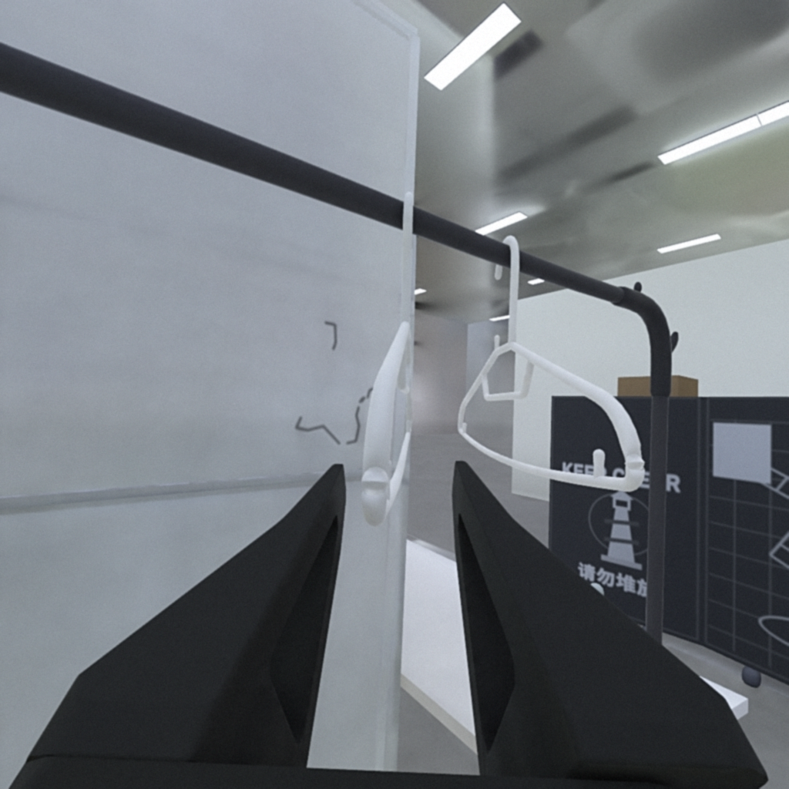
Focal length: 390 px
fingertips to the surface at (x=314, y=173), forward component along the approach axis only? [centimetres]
approx. 19.0 cm
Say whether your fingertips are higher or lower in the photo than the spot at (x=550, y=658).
higher
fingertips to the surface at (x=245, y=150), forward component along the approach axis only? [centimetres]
approx. 16.9 cm
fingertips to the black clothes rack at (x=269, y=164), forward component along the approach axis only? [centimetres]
approx. 17.5 cm
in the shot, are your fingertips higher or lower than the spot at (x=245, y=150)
lower
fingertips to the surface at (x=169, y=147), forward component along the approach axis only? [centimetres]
approx. 15.4 cm
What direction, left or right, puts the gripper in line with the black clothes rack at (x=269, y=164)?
left
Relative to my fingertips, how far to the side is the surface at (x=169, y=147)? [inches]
4.9 in left
